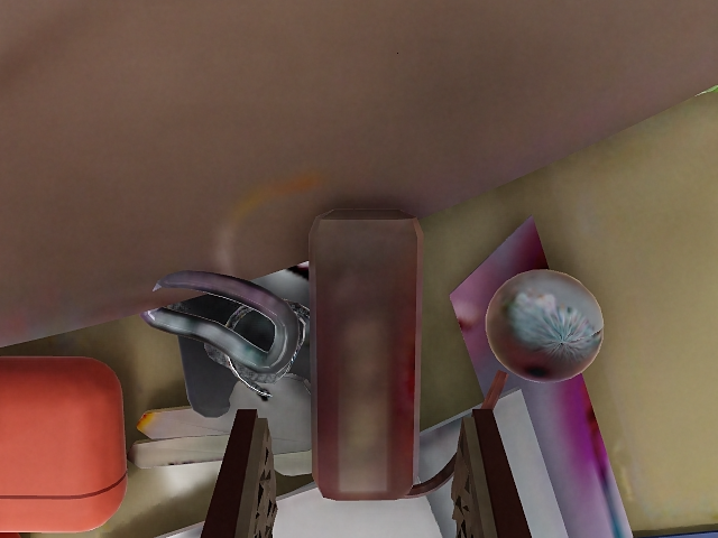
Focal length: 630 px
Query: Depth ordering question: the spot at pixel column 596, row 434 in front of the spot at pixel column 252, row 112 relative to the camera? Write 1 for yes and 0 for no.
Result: 0
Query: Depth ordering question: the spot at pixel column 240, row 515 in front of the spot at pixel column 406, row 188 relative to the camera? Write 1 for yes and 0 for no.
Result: 1
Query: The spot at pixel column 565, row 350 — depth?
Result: 13.1 centimetres
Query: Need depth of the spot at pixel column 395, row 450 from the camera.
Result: 12.9 centimetres
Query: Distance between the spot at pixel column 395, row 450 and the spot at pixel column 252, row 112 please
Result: 7.4 centimetres
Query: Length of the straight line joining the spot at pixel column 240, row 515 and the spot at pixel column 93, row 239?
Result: 6.4 centimetres
